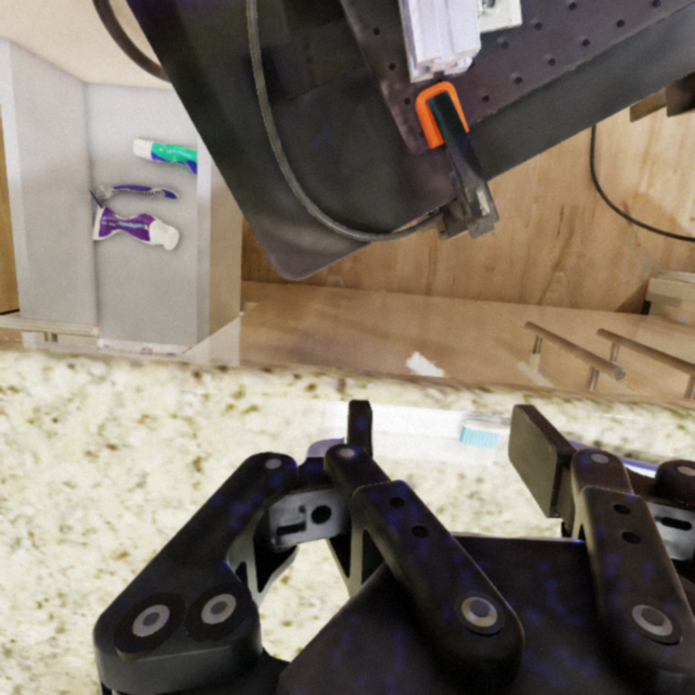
From the camera's viewpoint, the farther of the gray cord at (340, 229) and the surface at (405, 249) is the surface at (405, 249).
From the camera's viewpoint, the farther of the toothbrush at (478, 436) and the surface at (642, 190) is the surface at (642, 190).
From the camera's viewpoint, the farther of the green tube at (173, 152) and the surface at (188, 570) is the green tube at (173, 152).
From the camera's viewpoint, the farther of the surface at (58, 528) and the razor at (138, 190) is the razor at (138, 190).
From the camera's viewpoint, the farther of the surface at (203, 619) and the surface at (451, 155) is the surface at (451, 155).
Measured from the camera, the surface at (118, 498) is 0.298 meters away.
